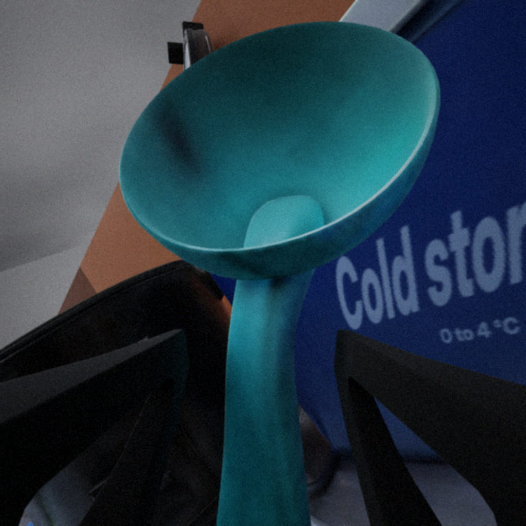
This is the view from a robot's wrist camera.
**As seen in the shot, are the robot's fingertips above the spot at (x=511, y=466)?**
yes

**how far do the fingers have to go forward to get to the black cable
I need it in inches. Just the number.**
7.7

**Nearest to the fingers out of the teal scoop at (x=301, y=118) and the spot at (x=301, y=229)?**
spot at (x=301, y=229)

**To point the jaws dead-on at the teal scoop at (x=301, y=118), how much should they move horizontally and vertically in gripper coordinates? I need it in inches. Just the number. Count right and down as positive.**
0.7, -2.8

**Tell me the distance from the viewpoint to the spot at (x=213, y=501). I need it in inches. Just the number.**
13.9

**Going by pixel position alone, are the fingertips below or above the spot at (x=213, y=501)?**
above

